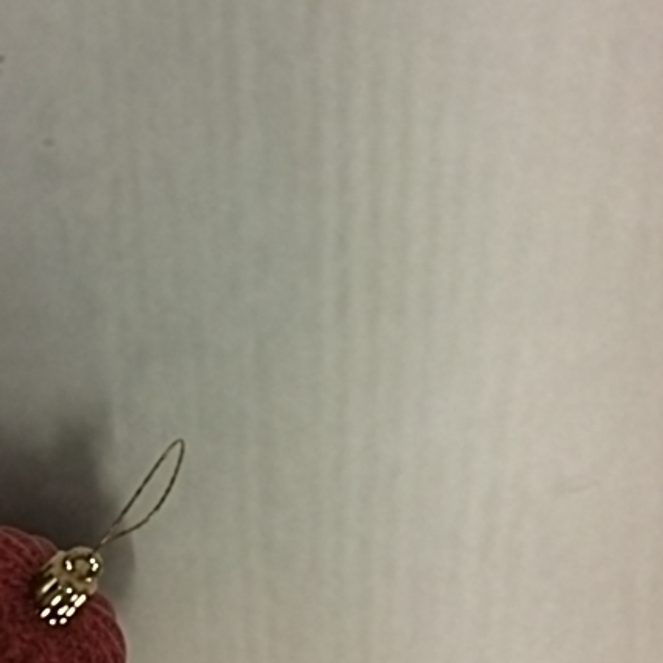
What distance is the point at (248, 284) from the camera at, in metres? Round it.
0.22 m.
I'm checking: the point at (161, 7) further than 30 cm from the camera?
no
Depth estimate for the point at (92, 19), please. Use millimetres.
It's about 201 mm away.
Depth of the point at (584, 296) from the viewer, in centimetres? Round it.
Maybe 22 cm.
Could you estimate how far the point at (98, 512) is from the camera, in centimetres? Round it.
I'd say 25 cm.
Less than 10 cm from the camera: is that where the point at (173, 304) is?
no
